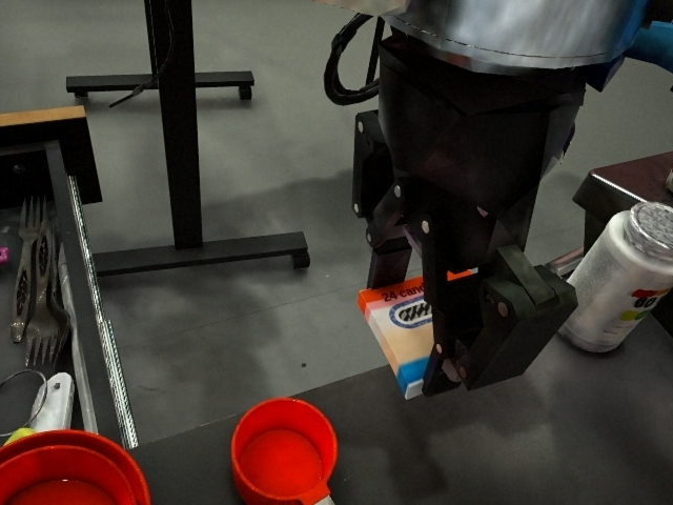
In this image, is the small red measuring cup at pixel x=281, y=445 over 15 centimeters away from the camera? Yes or no? Answer: yes
From where this photo was taken, how far away is the spot at x=341, y=326? Answer in centimeters. Answer: ~141.6 centimeters
I want the one farther from the camera, the spot at x=261, y=210 or the spot at x=192, y=79. Answer: the spot at x=261, y=210
